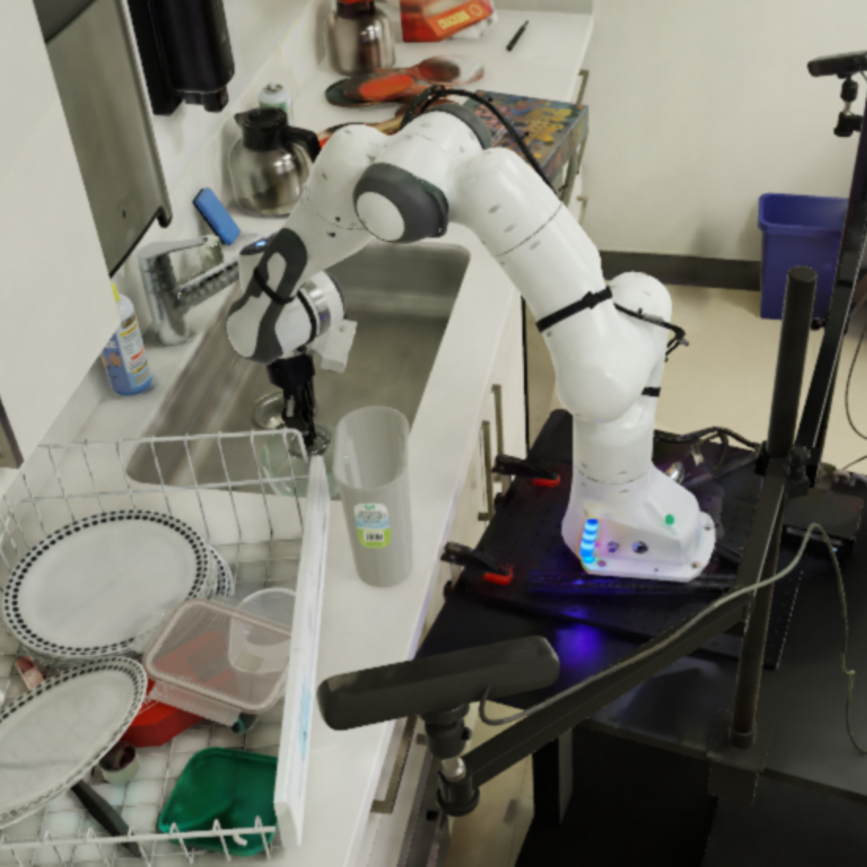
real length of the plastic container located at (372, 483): 0.25 m
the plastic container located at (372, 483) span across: 0.09 m
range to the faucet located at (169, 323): 2.15 m
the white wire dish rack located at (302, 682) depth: 1.48 m
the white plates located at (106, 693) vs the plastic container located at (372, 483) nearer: the white plates
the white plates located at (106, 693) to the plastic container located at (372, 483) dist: 0.47 m
